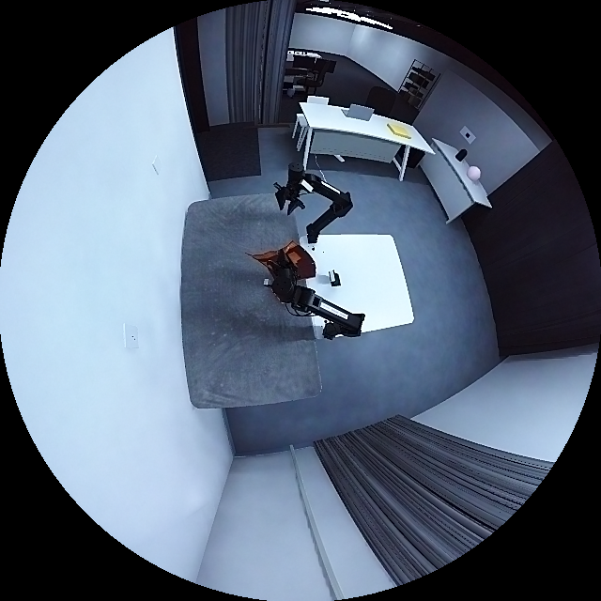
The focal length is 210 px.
Query: Looking from the camera, how much further away is pixel (192, 163) than pixel (173, 202) in meters?
Result: approx. 0.30 metres
Query: distance camera pixel (313, 414)
I need it in meters.
Result: approx. 1.76 metres
Query: Tell me which of pixel (328, 497) and pixel (186, 157) is more distant from the lens.
Result: pixel (186, 157)
Query: Tell me the distance between pixel (173, 202) and pixel (313, 414). I need it in meters.
Result: approx. 2.06 metres
Query: Could you work out the distance between pixel (186, 157) and pixel (328, 497) in meters?
Result: approx. 2.55 metres
Query: Guess how far pixel (247, 415) is from the lens. I need it in meters.
Result: approx. 1.68 metres
